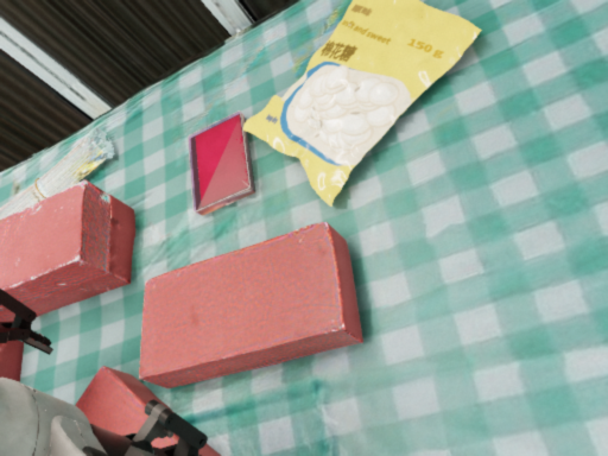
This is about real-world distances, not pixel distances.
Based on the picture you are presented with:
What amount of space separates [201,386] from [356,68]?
1.269 feet

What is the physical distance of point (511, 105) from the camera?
572 mm

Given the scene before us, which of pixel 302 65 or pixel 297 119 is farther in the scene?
pixel 302 65

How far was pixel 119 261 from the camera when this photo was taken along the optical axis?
703 millimetres

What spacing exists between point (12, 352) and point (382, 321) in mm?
507

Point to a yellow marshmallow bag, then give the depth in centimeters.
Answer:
[390,70], 61.9 centimeters

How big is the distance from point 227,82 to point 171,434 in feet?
1.689

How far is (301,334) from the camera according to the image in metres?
0.520

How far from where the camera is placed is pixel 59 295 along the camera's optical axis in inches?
28.18

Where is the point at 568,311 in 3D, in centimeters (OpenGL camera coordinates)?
(22.0, -7.0, -46.7)

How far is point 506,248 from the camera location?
514 mm

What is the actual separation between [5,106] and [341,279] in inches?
40.76

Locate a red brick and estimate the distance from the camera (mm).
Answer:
(286, 316), 536 mm

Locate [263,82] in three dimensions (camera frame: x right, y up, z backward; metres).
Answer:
(-0.055, 0.195, -0.754)

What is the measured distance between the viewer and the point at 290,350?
54.3cm

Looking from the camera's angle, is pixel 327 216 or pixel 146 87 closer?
pixel 327 216

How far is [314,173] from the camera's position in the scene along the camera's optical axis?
62.6 centimetres

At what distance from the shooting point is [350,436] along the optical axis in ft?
1.663
